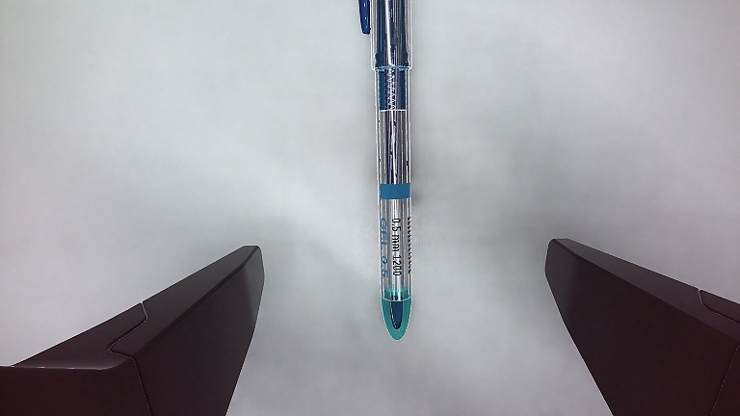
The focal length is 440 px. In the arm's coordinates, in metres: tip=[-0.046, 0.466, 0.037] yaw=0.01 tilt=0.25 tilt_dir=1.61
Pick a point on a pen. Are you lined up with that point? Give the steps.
Pen: at (397, 127)
Where the gripper would land: (399, 242)
Gap right in the image ≈ -0.001 m
Gap up in the image ≈ 0.034 m
Image right, in the arm's axes = (cos(yaw), sin(yaw)) = (cos(0.01), sin(0.01)) = (1.000, 0.010)
Image up, in the arm's axes = (-sin(yaw), cos(yaw)) = (-0.010, 1.000)
Move = gap right × image right + gap up × image up = -0.001 × (1.000, 0.010) + 0.034 × (-0.010, 1.000) = (-0.001, 0.034) m
Target = tip + move = (-0.046, 0.466) + (-0.001, 0.034) = (-0.047, 0.500) m
Distance to move = √((-0.001)² + 0.034²) = 0.034 m
Lined up (within 0.02 m)? 0.034 ≥ 0.02, so no
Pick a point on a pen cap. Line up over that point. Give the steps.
Pen cap: at (387, 30)
Where the gripper would land: (399, 242)
Gap right in the image ≈ -0.002 m
Gap up in the image ≈ 0.061 m
Image right, in the arm's axes = (cos(yaw), sin(yaw)) = (cos(0.01), sin(0.01)) = (1.000, 0.010)
Image up, in the arm's axes = (-sin(yaw), cos(yaw)) = (-0.010, 1.000)
Move = gap right × image right + gap up × image up = -0.002 × (1.000, 0.010) + 0.061 × (-0.010, 1.000) = (-0.003, 0.061) m
Target = tip + move = (-0.046, 0.466) + (-0.003, 0.061) = (-0.049, 0.527) m
Distance to move = √((-0.003)² + 0.061²) = 0.061 m
Lined up to begin with (within 0.02 m)? 0.061 ≥ 0.02, so no
